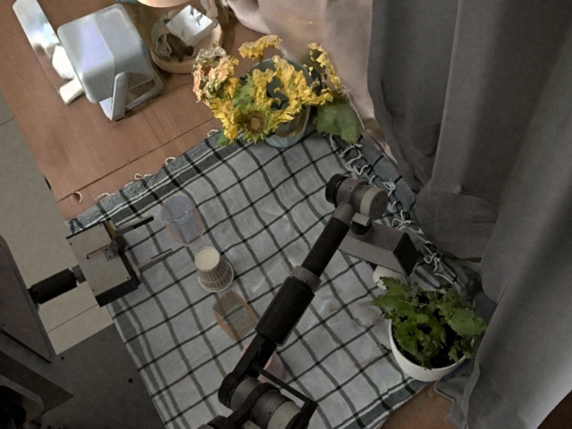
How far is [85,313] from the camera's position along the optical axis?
2.377 m

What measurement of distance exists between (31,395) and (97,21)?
3.099ft

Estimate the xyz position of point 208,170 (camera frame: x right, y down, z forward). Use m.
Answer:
(-0.169, -0.097, 1.685)

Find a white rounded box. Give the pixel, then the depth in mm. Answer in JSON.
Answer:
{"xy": [106, 45], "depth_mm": 1628}

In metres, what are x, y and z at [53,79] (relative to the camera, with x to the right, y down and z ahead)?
(-0.554, -0.320, 1.830)

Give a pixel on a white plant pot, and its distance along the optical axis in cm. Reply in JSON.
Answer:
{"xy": [419, 332], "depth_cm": 128.0}

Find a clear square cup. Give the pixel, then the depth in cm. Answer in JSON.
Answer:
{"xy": [234, 308], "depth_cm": 144.6}

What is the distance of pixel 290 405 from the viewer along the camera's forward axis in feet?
3.561

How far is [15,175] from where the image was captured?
8.589ft

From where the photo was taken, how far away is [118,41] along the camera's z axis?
1632 millimetres

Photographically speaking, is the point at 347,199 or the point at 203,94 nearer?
the point at 347,199

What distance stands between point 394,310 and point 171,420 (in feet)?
1.591

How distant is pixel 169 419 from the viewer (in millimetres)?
1461

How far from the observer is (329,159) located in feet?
5.477

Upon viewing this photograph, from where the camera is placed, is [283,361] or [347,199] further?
[283,361]

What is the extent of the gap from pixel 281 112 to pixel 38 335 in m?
0.624

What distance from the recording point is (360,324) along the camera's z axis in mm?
1504

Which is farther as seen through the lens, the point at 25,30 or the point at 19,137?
the point at 19,137

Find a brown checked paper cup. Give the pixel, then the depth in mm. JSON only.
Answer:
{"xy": [217, 268], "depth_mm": 1494}

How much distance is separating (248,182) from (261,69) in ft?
0.798

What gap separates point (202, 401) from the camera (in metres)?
1.470

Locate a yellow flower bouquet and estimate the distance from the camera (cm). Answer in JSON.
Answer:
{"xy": [332, 113], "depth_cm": 150.7}
